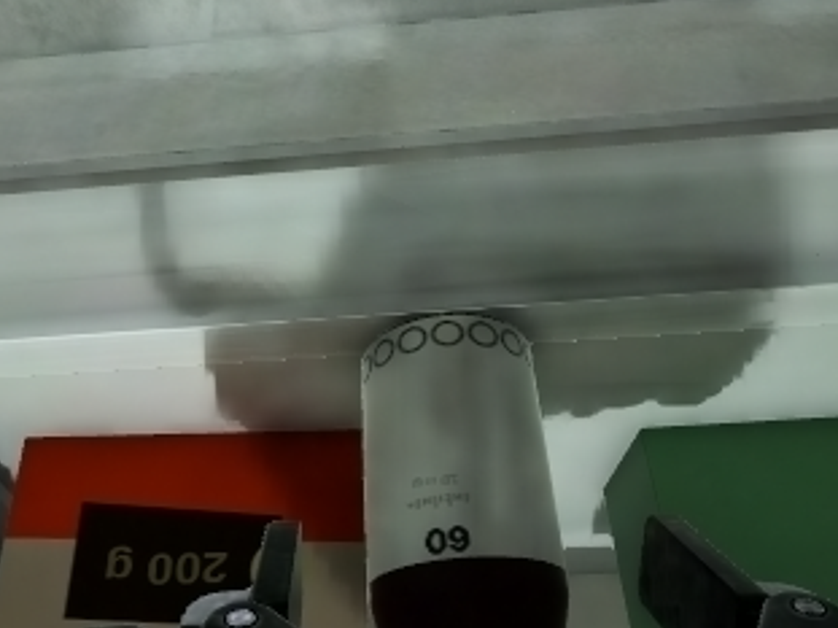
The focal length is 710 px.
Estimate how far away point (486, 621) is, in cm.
15.1
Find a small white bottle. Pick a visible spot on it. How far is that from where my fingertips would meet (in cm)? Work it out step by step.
Where the fingertips would meet: pixel (467, 535), depth: about 17.0 cm
Small white bottle: pixel (454, 537), depth: about 15.7 cm
Forward = object depth - fingertip depth = 15.7 - 17.0 = -1.3 cm
Right of the fingertips: about -0.5 cm
Down from the fingertips: about -0.1 cm
Straight-line distance = sqrt(forward^2 + right^2 + down^2) = sqrt((-1.3)^2 + (-0.5)^2 + (-0.1)^2) = 1.4 cm
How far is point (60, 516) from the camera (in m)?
0.23
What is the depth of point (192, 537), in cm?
22.8
